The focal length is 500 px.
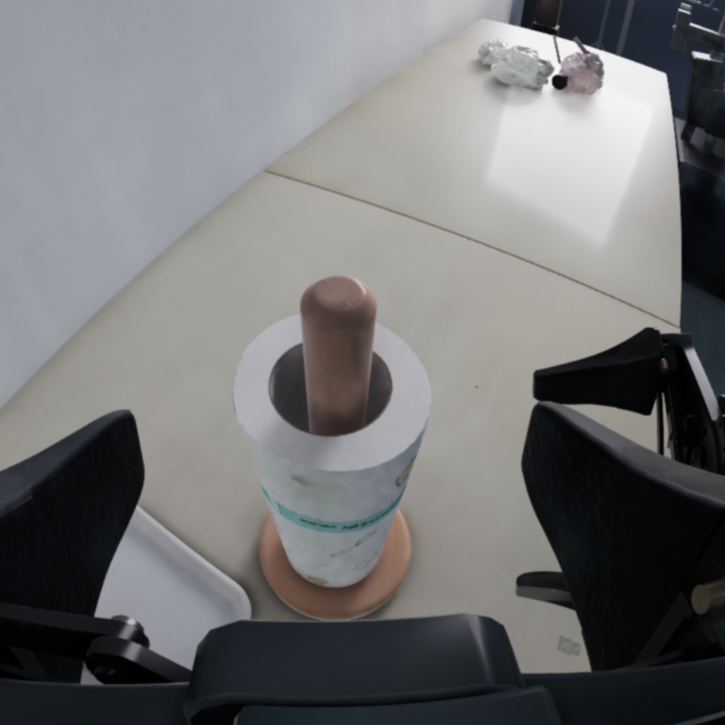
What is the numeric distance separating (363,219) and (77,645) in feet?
2.256

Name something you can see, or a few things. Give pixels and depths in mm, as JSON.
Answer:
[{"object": "white paper towel roll", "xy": [328, 495], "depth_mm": 198}, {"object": "wooden paper towel holder", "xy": [332, 371], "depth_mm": 174}, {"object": "crumpled clear bag", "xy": [510, 70], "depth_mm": 987}]

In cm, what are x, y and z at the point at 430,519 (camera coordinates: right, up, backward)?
(6.4, -14.5, -44.0)

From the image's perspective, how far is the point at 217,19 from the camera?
509 millimetres

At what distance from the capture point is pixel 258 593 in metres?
0.393

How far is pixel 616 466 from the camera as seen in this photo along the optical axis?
0.085 m

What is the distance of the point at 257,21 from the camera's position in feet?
1.876

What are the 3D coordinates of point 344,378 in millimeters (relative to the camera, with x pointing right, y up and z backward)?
(-7, -6, -178)

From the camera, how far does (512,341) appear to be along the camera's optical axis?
22.30 inches

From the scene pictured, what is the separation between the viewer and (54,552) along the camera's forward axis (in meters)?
0.072

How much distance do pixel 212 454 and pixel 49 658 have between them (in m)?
0.415

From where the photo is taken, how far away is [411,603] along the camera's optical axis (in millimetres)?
394

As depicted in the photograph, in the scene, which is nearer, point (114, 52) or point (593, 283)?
point (114, 52)

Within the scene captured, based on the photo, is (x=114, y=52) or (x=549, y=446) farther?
(x=114, y=52)

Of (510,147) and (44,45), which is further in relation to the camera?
(510,147)

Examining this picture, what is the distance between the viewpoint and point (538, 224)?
2.308ft

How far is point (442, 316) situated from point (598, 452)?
0.501 meters

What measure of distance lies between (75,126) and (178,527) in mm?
421
